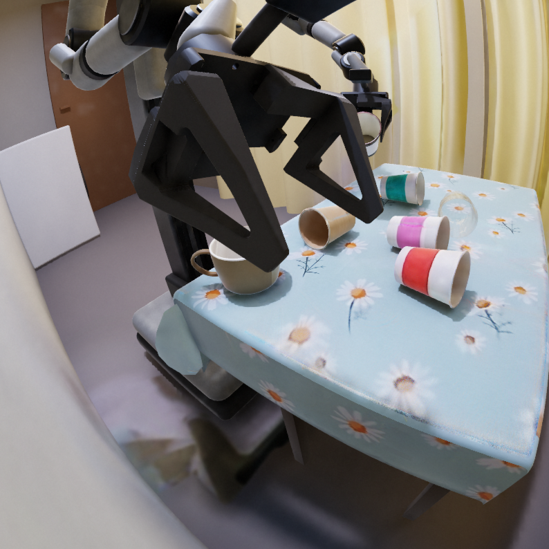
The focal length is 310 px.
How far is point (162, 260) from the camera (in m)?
1.588
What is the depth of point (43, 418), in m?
0.261
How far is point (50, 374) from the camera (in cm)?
46.1
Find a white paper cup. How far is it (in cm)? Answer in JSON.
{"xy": [429, 280], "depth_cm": 36.5}
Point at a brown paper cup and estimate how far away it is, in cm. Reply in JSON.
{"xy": [322, 220], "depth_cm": 58.9}
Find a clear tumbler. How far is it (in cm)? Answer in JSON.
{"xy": [463, 208], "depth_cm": 57.0}
